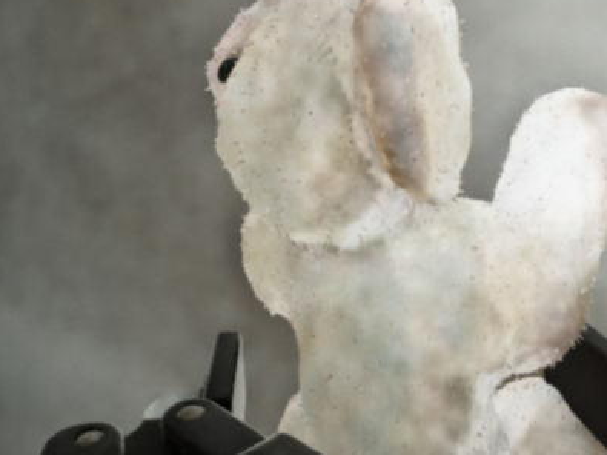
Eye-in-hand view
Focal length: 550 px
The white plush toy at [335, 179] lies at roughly 4.2 inches from the camera.
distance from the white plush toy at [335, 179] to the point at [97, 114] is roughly 4.7 inches
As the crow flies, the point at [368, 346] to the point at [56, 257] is 5.4 inches.
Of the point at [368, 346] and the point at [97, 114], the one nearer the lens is the point at [368, 346].
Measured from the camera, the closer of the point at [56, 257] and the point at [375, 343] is the point at [375, 343].
